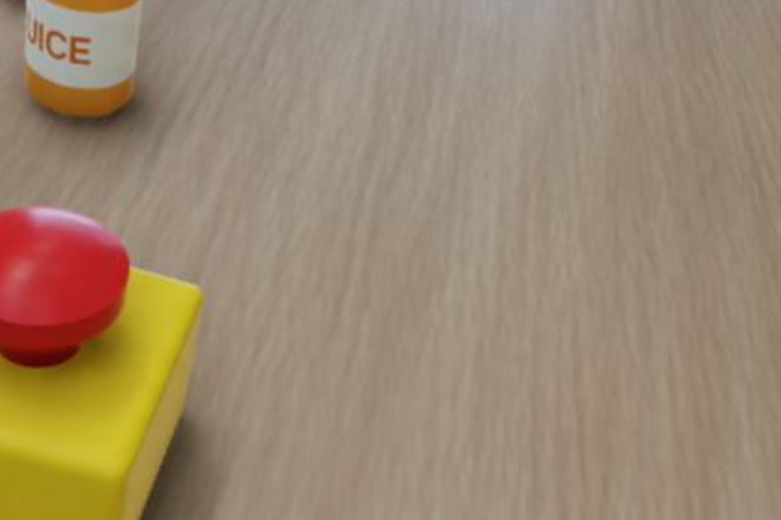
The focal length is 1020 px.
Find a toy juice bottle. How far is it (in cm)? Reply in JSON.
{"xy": [70, 0], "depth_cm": 37.2}
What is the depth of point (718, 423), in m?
0.375
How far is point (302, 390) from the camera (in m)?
0.337
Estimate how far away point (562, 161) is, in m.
0.477
